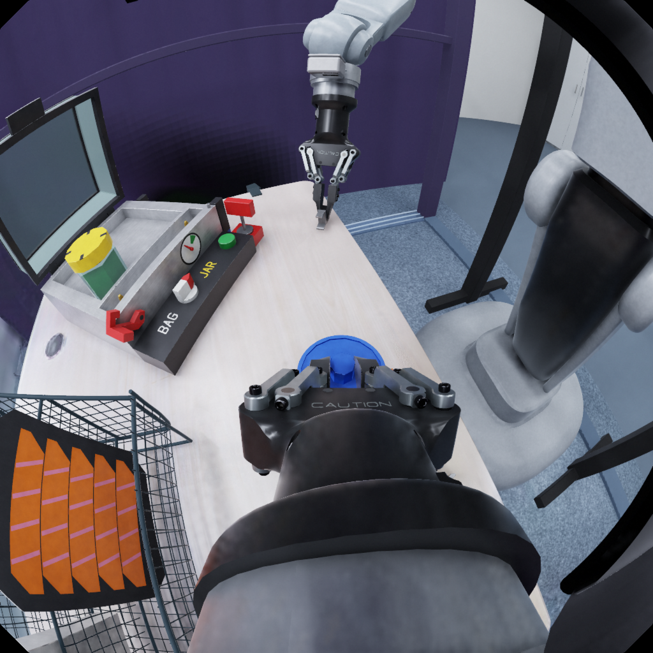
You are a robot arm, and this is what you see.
Given the wire mesh basket at <133, 397> and the yellow lid at <83, 251>, return the one closer to the camera. Use a full sentence.
From the camera's viewpoint, the closer of the wire mesh basket at <133, 397> and the yellow lid at <83, 251> is the wire mesh basket.
How far away does the sealer at <199, 263> sit from the point where this was shot, in centimetres? Use a full sentence.
In camera coordinates, the sealer at <199, 263> has a depth of 37.7 centimeters.
Measure the straight-line distance from the wire mesh basket at <133, 397> to the yellow lid at <83, 251>. Use centimetres. Use a full sentence.
The yellow lid at <83, 251> lies at a distance from the wire mesh basket at <133, 397> of about 20.9 centimeters.
I'd like the distance from the camera to the red switch at <234, 203>. Use centimetres. Use a full sentence.
In this image, the depth of the red switch at <234, 203> is roughly 38.7 centimeters.
depth of point <60, 111>
Use centimetres. Use a full sentence.
Relative to the camera, point <60, 111> sits at a depth of 21.3 centimeters.
